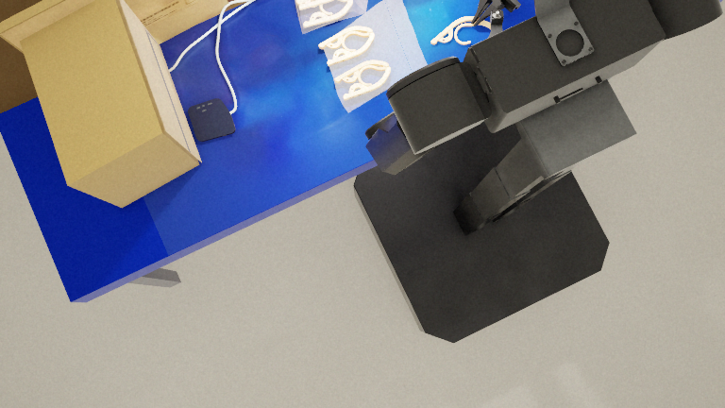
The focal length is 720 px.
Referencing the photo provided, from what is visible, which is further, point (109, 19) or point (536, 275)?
point (536, 275)

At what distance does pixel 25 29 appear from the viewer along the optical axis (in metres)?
1.369

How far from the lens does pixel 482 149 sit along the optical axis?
7.075ft

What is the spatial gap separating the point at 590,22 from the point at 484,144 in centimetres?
113.4

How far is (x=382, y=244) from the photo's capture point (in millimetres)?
2118

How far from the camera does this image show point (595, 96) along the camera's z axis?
1.132 metres

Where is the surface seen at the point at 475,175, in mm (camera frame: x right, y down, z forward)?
(337, -86, 2145)

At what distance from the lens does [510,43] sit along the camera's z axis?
3.361ft

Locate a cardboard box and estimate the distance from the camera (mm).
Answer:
[107,146], 1350 mm

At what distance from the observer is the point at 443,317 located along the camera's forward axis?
208.5 centimetres

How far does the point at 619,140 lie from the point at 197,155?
0.926m

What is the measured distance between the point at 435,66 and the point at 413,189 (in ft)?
3.726

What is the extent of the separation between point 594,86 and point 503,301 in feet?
3.499

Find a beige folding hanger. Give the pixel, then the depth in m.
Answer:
[368,31], 1.672 m

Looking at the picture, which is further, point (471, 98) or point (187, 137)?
point (187, 137)

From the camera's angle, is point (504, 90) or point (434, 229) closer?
point (504, 90)

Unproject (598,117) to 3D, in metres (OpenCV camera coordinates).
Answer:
(0.370, -0.136, 1.127)

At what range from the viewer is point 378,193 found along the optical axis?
7.021 ft

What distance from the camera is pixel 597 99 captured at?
113.1 cm
